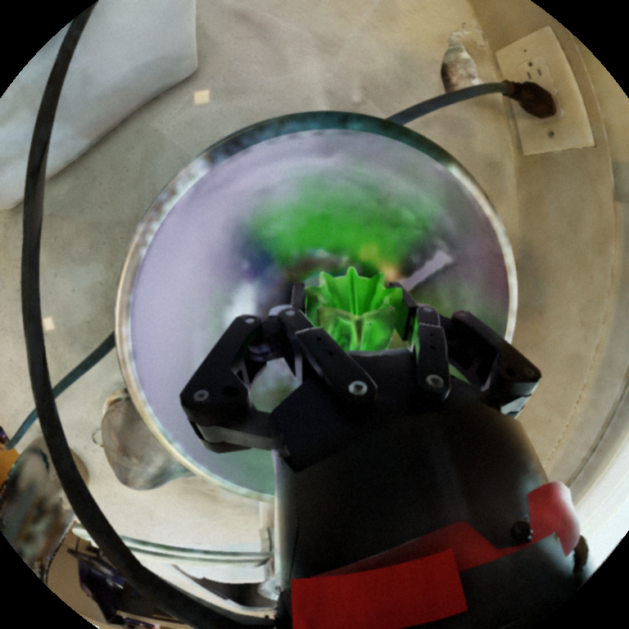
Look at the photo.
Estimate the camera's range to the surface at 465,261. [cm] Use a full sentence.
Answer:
Relative to the camera, the surface at 465,261 sits at a depth of 13.4 cm.
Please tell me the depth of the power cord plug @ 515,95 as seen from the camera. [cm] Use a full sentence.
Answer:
The camera's distance to the power cord plug @ 515,95 comes out to 10.4 cm.
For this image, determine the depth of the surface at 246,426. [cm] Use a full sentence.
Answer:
Measured from the camera, the surface at 246,426 is 7.6 cm away.
